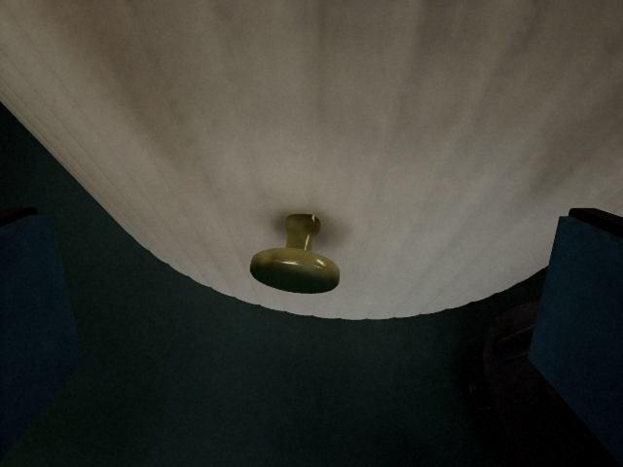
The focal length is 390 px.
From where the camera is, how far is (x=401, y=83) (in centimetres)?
6.3

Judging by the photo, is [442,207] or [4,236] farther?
[442,207]

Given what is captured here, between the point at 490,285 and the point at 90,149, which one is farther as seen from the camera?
the point at 490,285

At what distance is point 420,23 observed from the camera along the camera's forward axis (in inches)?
2.12

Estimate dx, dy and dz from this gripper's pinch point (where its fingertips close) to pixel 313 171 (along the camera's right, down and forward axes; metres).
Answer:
(0.001, -0.024, 0.020)

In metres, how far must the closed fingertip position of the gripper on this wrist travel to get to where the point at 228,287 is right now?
0.137

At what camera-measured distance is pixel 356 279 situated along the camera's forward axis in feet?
0.489

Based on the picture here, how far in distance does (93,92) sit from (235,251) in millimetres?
74

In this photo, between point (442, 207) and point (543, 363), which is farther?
point (442, 207)

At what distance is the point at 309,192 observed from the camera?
0.314ft

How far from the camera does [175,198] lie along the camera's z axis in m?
0.118

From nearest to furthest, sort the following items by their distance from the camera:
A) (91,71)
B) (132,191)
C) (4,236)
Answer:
(4,236) < (91,71) < (132,191)

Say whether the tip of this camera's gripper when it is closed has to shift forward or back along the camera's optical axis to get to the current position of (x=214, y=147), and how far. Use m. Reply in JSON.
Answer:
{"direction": "forward", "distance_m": 0.018}

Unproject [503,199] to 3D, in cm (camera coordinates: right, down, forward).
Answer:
(4.8, -0.8, 9.7)

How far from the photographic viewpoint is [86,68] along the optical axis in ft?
0.247

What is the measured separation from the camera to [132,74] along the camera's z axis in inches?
2.82

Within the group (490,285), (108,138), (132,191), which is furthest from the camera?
(490,285)

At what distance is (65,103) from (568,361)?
115 millimetres

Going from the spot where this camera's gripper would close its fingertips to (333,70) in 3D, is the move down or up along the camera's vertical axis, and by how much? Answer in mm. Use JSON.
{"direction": "up", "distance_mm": 36}

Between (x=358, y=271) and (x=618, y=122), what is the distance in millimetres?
86

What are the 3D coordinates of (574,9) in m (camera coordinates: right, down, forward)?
(0.035, -0.030, 0.051)

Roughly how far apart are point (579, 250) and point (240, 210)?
0.080 meters

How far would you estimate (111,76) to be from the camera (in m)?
0.074

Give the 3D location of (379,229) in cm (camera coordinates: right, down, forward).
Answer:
(1.9, -0.1, 10.9)

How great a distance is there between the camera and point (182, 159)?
0.094 m
